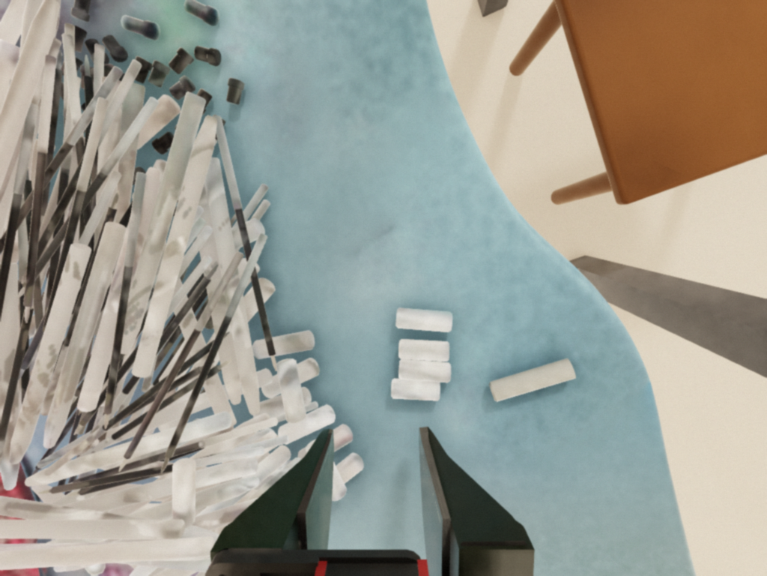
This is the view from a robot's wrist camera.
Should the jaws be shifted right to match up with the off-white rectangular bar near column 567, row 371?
Yes.

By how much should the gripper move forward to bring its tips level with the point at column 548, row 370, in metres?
~0.010 m.

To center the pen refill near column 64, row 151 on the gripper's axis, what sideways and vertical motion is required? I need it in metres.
Left by 0.147 m, up by 0.143 m.

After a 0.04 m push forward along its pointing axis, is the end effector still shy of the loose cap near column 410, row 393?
No.

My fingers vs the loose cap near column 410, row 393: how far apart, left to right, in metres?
Right by 0.016 m.

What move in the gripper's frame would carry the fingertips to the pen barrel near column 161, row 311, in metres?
Left by 0.103 m, up by 0.068 m, forward by 0.006 m.

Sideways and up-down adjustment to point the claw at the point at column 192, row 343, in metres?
Left by 0.090 m, up by 0.052 m.

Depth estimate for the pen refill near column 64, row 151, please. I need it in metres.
~0.196 m.

